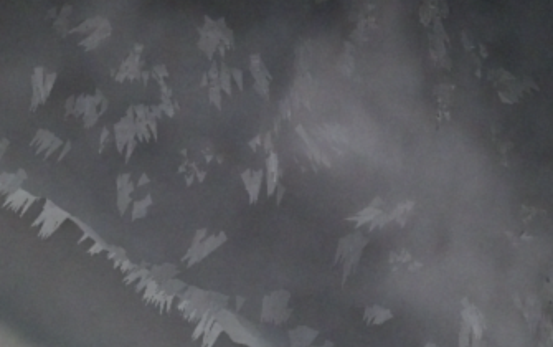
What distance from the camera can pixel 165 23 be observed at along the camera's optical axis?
23.27 inches

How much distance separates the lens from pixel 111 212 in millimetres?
612

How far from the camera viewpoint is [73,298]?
70.2 cm

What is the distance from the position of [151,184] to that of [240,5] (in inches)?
1.39

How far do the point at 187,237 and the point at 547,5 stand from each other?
0.073m

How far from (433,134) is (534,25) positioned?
26 millimetres

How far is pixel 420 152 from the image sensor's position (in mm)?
598

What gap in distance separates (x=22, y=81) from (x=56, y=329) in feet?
0.380

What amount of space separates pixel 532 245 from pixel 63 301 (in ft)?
0.421

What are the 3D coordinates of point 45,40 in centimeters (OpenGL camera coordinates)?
(-3.8, 2.2, -58.9)

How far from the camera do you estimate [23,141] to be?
60.8 cm

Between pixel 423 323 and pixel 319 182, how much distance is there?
3.3 centimetres

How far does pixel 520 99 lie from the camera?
60.2 centimetres

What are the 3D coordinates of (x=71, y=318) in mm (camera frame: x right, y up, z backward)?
(-41, -29, -702)

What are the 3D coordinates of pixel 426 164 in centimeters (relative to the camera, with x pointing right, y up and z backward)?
(2.5, 0.2, -59.9)

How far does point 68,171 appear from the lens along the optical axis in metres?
0.609

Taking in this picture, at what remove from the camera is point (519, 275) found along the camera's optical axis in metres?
0.610

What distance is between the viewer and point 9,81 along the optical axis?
59.5cm
